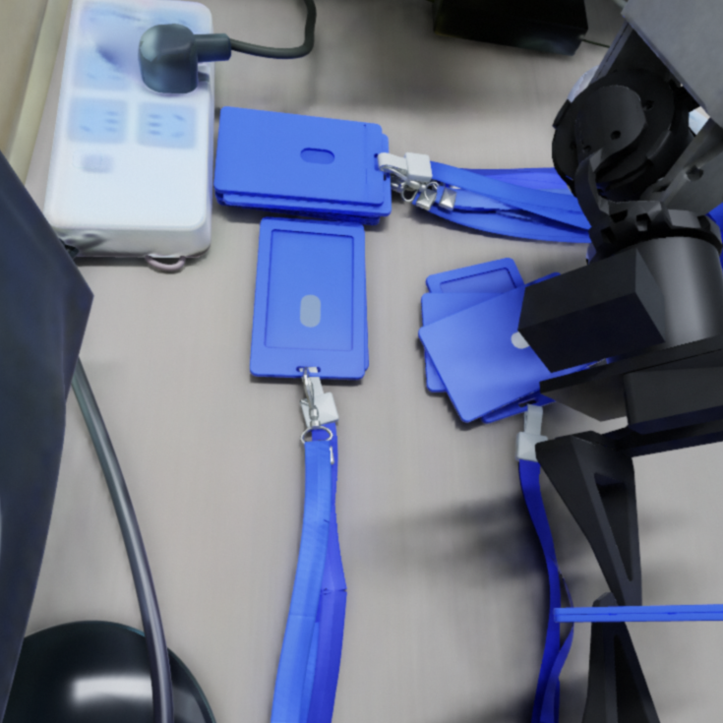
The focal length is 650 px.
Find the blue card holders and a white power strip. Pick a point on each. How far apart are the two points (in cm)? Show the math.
Blue card holders: pixel (306, 289), depth ≈ 41.6 cm
White power strip: pixel (111, 123), depth ≈ 40.1 cm
Offset across the image ≈ 15.5 cm
Depth offset = 41.6 - 40.1 = 1.5 cm
Total distance = √(offset across the image² + depth offset²) = √(15.5² + 1.5²) = 15.6 cm
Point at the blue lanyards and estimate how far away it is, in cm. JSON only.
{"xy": [332, 648], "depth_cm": 34.2}
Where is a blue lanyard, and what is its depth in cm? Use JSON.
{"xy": [551, 682], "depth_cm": 35.2}
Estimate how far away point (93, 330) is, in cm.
38.3
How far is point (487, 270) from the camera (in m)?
0.457
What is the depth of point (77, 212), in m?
0.372
